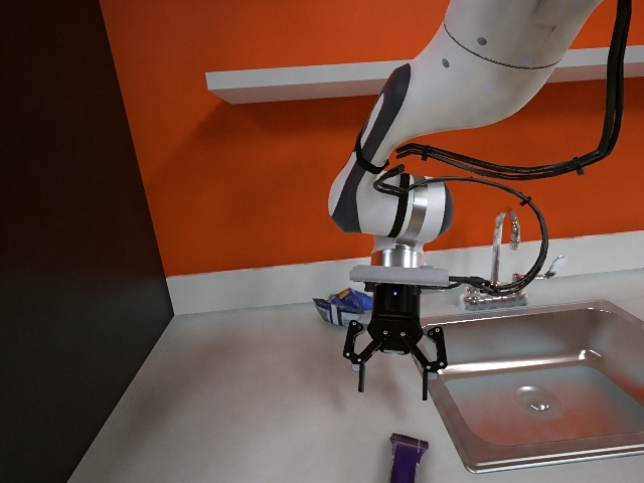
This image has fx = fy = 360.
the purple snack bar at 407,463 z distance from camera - 436 mm.
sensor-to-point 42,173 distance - 495 mm.
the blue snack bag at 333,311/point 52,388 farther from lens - The blue snack bag at 333,311.
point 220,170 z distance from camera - 800 mm.
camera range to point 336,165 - 812 mm.
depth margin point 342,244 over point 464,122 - 517 mm.
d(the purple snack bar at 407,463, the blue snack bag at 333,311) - 366 mm.
